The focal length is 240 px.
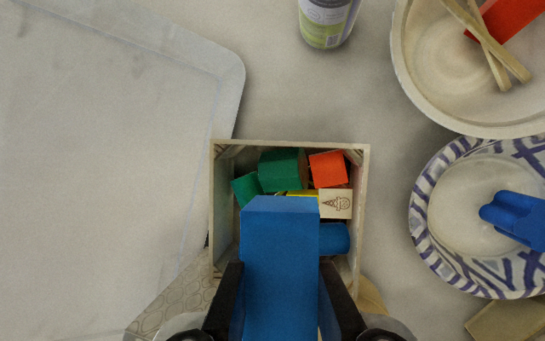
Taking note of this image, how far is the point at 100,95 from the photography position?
0.195 metres

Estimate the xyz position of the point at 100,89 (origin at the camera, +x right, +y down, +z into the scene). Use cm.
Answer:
(-13.8, -6.4, 19.4)

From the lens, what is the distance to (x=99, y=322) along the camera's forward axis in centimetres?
24.5

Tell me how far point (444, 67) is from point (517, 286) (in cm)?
20.0

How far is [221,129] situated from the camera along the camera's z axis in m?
0.246

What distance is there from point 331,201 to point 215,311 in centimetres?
16.5

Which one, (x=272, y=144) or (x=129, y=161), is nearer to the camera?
(x=272, y=144)

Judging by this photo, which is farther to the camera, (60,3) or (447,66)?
(447,66)

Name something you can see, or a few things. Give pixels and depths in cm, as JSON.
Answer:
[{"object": "chopstick", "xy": [524, 76], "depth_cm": 20.2}, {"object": "eight sided green block", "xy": [272, 169], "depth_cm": 21.6}, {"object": "blue block", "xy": [510, 218], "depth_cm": 20.0}]

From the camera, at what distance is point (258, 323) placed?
93 millimetres

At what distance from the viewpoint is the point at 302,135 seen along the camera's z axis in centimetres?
25.4

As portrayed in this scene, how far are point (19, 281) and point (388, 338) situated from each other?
287 millimetres

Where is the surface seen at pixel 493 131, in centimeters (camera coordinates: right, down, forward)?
(15.9, -2.8, 17.5)

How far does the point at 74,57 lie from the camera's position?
0.595 ft

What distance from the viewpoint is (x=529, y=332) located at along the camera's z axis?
0.204 m

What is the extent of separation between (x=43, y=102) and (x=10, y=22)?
2.03 inches

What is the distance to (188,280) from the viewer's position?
0.218 metres
